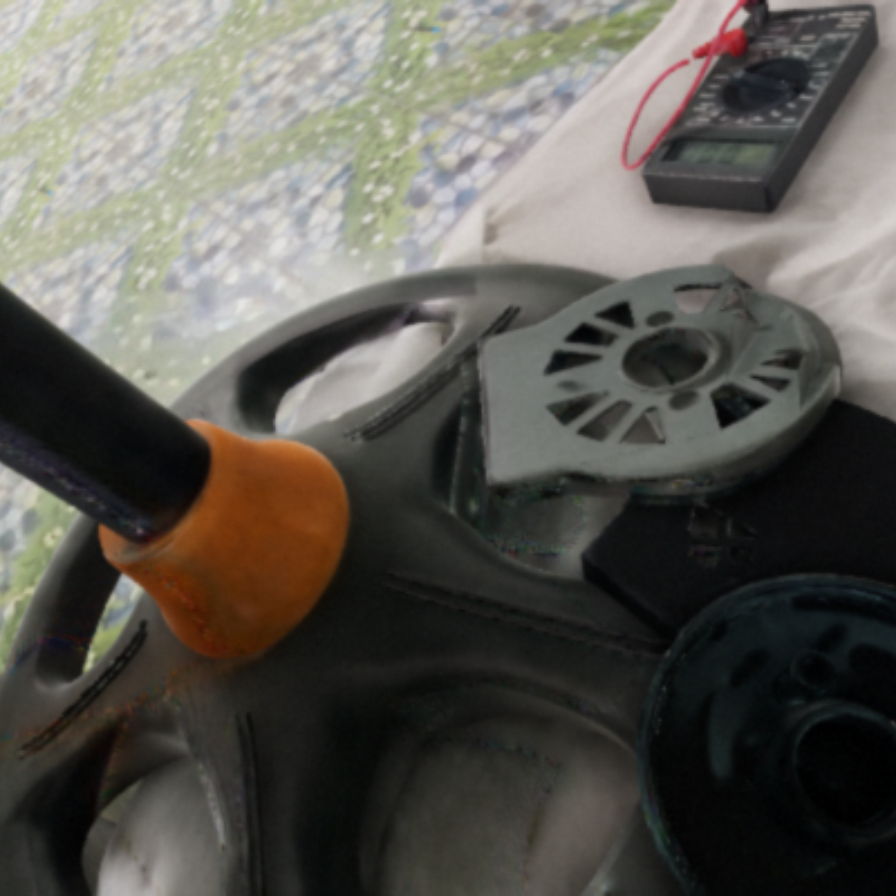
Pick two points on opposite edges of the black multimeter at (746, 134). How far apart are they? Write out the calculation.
Actual size ≈ 13.1 cm
Endpoints: (695, 208), (835, 6)
Size in the image = √((835 - 695)² + (208 - 6)²) = 246 px
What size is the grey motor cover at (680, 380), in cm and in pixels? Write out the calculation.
Actual size ≈ 14.2 cm
Endpoints: (481, 394), (842, 369)
Size in the image = √((842 - 481)² + (394 - 369)²) = 362 px
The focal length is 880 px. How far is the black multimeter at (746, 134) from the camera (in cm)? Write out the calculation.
Depth = focal length × actual size / size in the image = 880 × 13.1 / 246 = 46.9 cm
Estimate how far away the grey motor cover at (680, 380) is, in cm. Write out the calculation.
Depth = focal length × actual size / size in the image = 880 × 14.2 / 362 = 34.5 cm
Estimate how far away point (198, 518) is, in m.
0.302
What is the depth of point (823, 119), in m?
0.434
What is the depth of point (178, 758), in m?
0.417
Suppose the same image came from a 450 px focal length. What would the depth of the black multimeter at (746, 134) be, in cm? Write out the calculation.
Depth = focal length × actual size / size in the image = 450 × 13.1 / 246 = 24.0 cm
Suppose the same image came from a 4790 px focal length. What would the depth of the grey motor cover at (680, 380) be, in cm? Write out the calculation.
Depth = focal length × actual size / size in the image = 4790 × 14.2 / 362 = 187.9 cm
